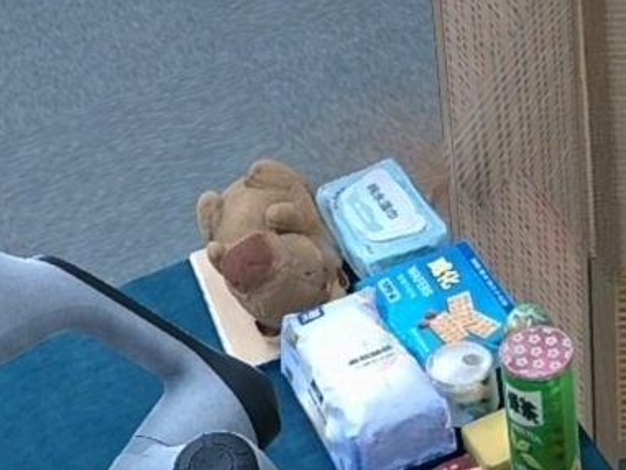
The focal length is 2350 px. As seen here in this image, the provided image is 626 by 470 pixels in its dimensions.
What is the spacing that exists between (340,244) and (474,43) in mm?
707

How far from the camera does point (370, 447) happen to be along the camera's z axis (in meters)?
2.467

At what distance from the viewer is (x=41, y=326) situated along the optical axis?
1919mm

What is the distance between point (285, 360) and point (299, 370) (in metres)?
0.040

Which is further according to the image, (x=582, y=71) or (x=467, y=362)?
(x=582, y=71)

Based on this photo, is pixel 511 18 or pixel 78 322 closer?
pixel 78 322

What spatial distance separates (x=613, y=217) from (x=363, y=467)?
0.818 meters

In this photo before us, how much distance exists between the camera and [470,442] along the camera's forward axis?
2.484 m

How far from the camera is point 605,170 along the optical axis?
3.106m

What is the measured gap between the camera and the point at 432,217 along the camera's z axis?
273.6cm

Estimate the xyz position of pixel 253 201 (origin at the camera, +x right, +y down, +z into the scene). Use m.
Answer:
(-0.068, -0.039, 2.705)

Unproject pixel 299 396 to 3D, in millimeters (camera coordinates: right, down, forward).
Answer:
(-15, 179, 2600)

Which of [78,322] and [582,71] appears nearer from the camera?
[78,322]

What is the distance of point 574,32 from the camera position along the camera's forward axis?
2983mm

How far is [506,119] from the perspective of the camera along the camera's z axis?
3.360 m

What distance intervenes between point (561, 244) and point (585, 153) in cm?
25.8

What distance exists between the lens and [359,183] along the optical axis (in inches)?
110.01
